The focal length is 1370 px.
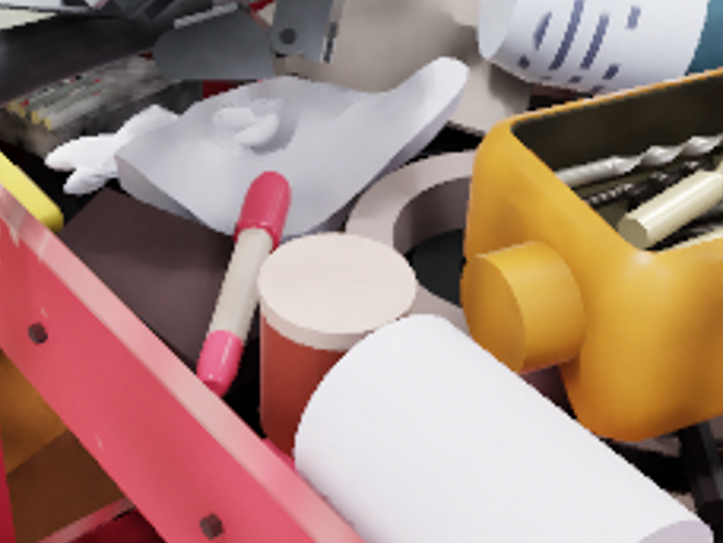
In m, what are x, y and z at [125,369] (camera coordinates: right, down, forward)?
(-0.069, 0.029, 0.401)

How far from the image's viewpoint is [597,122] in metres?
0.434

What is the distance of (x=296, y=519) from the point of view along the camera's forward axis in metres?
0.347

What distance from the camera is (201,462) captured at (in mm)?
382

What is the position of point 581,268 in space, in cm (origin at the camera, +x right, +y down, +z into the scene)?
(5.7, -0.1, 37.5)

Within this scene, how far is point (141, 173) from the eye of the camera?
0.468 meters

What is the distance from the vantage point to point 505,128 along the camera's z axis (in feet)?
1.343

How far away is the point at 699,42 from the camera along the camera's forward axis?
50.2cm

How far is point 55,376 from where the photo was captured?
1.487ft

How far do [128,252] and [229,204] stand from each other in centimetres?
4.6

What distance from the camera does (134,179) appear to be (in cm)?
47.4

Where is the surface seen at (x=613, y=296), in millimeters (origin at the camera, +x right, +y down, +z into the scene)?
(64, 6, 368)

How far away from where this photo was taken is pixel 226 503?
378 millimetres
